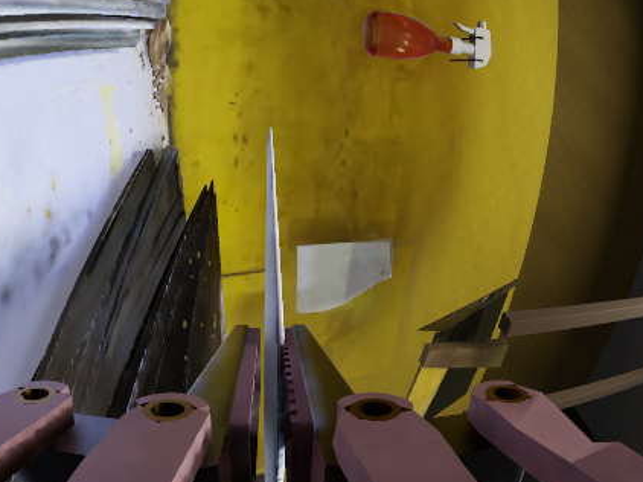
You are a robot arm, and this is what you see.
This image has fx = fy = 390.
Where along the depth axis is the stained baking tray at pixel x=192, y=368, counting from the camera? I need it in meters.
It's roughly 0.316 meters from the lens.

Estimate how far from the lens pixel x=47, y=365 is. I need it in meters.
It's 0.167 meters away.

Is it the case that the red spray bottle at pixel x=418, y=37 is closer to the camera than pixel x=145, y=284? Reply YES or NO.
NO.

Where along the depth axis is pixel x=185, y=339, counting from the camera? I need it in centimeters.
About 31.5 centimeters from the camera.

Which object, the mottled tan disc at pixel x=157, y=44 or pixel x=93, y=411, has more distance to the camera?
Probably the mottled tan disc at pixel x=157, y=44.

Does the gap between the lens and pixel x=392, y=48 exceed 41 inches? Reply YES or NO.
NO.

